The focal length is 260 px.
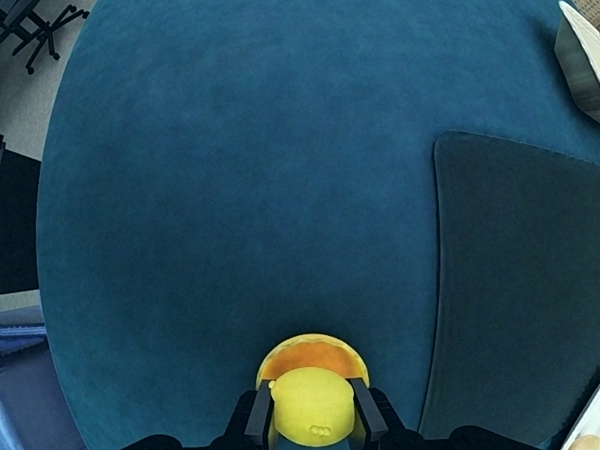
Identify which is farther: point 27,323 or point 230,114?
point 27,323

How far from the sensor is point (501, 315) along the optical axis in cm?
10.7

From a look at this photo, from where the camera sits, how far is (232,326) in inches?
4.37

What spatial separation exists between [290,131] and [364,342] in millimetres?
105

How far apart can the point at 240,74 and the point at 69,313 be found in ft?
0.577

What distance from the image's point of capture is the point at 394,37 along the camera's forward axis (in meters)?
0.122

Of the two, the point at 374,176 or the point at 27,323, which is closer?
the point at 374,176

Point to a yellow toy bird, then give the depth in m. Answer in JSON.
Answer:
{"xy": [309, 402], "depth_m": 0.067}

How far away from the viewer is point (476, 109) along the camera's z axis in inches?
4.66

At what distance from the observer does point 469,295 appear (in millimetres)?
108

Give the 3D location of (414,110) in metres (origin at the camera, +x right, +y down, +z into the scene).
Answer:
(0.060, -0.060, 0.118)

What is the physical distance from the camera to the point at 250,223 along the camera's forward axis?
4.50 inches

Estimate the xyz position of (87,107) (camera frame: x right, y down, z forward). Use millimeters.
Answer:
(-142, -79, 120)

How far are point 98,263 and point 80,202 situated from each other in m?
0.039

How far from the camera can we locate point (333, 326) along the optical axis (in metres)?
0.111

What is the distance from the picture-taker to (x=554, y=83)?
4.77 inches

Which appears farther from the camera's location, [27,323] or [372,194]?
[27,323]

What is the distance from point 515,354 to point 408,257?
101 millimetres
